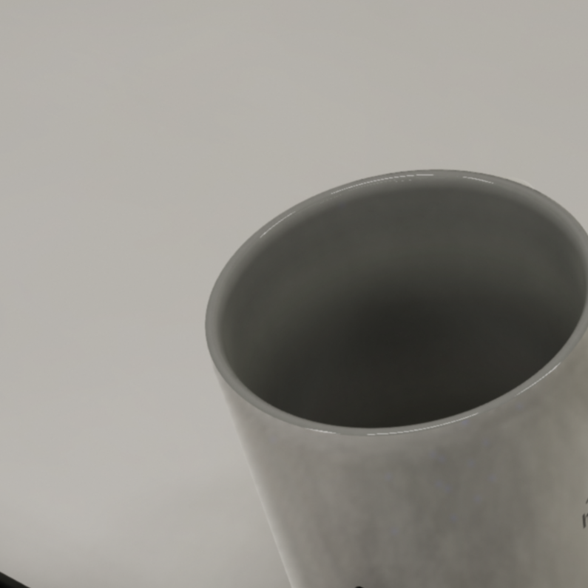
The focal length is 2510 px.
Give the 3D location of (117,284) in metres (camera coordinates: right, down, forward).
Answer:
(-0.053, -0.003, 0.752)

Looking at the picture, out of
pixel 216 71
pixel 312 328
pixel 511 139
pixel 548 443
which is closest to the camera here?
pixel 548 443

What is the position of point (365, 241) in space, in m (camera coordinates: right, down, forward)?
(0.016, -0.012, 0.567)

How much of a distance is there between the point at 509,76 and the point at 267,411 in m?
0.31

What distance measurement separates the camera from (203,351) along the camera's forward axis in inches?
28.41

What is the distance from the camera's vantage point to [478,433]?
0.50 m

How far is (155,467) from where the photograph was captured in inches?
27.12

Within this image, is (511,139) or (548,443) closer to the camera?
(548,443)

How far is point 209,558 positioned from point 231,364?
133 mm

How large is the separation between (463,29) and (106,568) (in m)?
0.25

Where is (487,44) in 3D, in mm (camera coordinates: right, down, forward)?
(62, -80, 810)

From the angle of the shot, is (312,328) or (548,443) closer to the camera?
(548,443)

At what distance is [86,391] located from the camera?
2.355 ft

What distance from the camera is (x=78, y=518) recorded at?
2.228 ft

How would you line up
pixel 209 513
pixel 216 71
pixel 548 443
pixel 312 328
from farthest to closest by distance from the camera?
pixel 216 71 > pixel 209 513 > pixel 312 328 > pixel 548 443

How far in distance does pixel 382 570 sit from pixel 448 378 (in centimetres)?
7.7

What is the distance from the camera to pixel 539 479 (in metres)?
0.52

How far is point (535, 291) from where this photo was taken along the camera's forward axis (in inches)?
22.06

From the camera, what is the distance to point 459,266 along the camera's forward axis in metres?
0.57

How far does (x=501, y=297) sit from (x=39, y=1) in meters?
0.35

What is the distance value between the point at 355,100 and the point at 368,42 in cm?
3.1

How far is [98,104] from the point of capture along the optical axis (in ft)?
2.70
